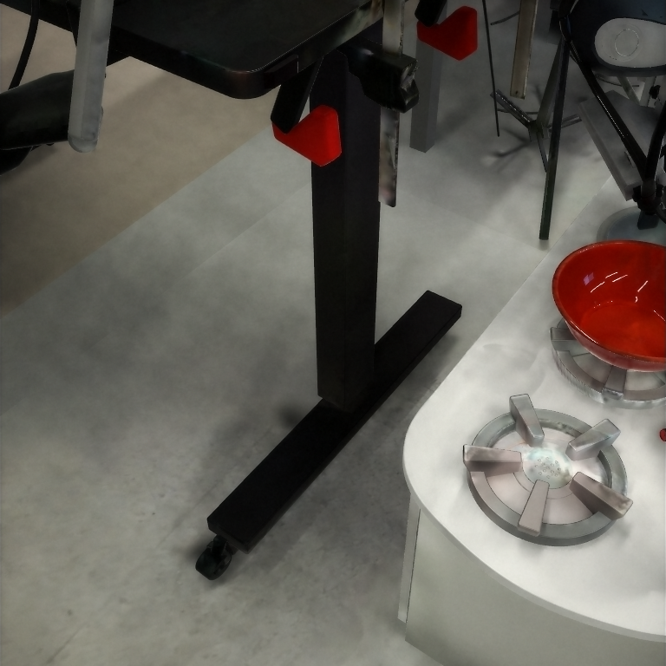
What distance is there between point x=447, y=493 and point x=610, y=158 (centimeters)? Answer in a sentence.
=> The segment joining point x=447, y=493 and point x=610, y=158 has a length of 34.4 centimeters.
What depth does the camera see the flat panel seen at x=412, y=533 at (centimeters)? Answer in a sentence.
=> Along the camera's viewing axis, the flat panel seen at x=412, y=533 is 87.5 centimeters out.
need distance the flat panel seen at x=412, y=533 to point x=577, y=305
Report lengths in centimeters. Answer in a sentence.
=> The distance of the flat panel seen at x=412, y=533 from point x=577, y=305 is about 29.3 centimeters.
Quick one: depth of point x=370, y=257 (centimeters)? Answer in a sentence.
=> In this image, the depth of point x=370, y=257 is roughly 107.1 centimeters.
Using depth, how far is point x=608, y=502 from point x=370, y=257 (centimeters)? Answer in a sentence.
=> Between point x=608, y=502 and point x=370, y=257, the distance is 50.5 centimeters.
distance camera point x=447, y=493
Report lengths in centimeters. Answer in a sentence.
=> Along the camera's viewing axis, point x=447, y=493 is 69.0 centimeters out.
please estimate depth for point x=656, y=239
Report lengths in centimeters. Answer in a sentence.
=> Point x=656, y=239 sits 97.6 centimeters from the camera.
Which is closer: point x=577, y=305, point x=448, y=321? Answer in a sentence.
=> Between point x=577, y=305 and point x=448, y=321, the one that comes first in depth is point x=577, y=305.
